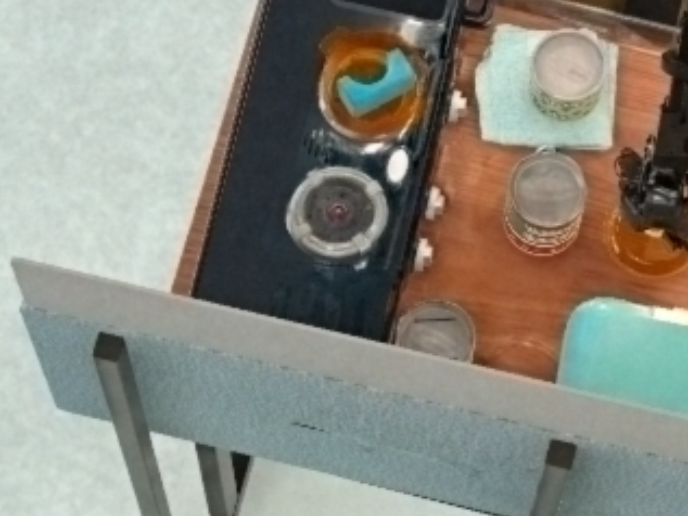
distance from camera to the blue arch block at <393, 81>: 2.38 metres
the surface at <370, 289> z distance from camera: 2.37 metres
the orange clear container at <341, 50> depth from viewpoint: 2.40 metres
distance from the surface at <387, 237> to the blue arch block at <393, 81>: 0.14 metres
the surface at <658, 397> depth estimate: 2.22 metres
the surface at <387, 237> z-depth: 2.38 metres
range to the surface at <426, 9>: 2.48 metres
